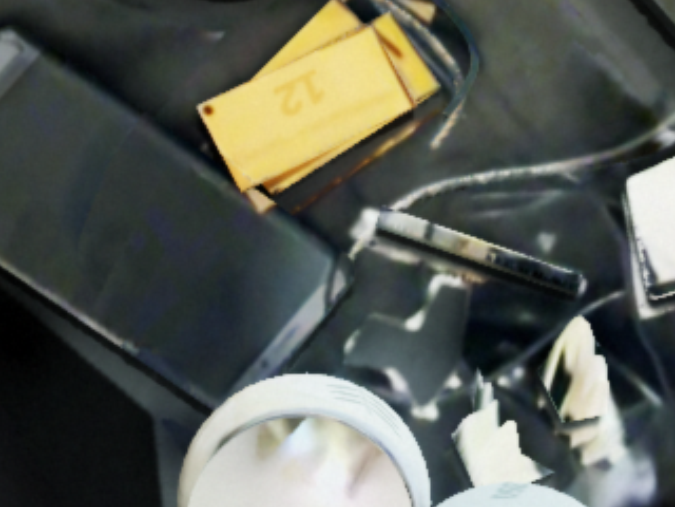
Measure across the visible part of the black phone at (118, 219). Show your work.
Physical size ≈ 7.4 cm
Opposite edges: (58, 306), (178, 135)
Size in the image = sqrt((178 - 58)^2 + (306 - 135)^2) = 209 px
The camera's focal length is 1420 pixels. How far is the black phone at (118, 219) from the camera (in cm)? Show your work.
Depth = focal length * physical size / size in the image = 1420 * 7.4 / 209 = 50.3 cm
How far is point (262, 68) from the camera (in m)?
0.510
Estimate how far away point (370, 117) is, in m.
0.506
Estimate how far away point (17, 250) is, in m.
0.504
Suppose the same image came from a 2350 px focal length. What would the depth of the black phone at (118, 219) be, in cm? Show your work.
Depth = focal length * physical size / size in the image = 2350 * 7.4 / 209 = 83.2 cm
